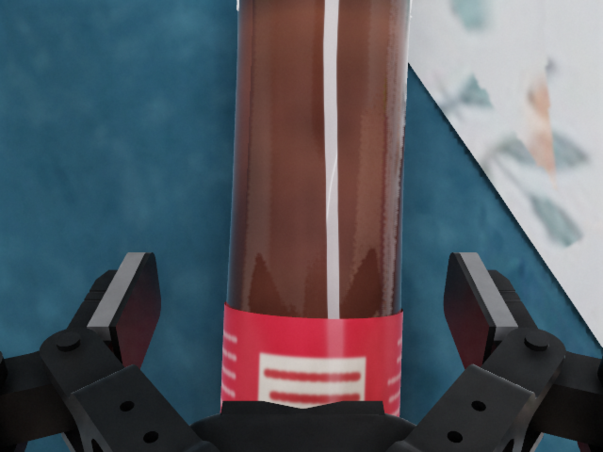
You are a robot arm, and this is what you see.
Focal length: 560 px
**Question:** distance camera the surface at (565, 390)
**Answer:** Around 11.7 centimetres.

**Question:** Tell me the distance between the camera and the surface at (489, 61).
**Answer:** Around 21.7 centimetres.

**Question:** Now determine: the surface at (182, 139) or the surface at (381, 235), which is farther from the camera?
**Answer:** The surface at (182, 139).

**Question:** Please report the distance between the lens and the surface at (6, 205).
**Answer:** Around 21.9 centimetres.

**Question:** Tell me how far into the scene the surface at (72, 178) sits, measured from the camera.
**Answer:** Around 21.9 centimetres.

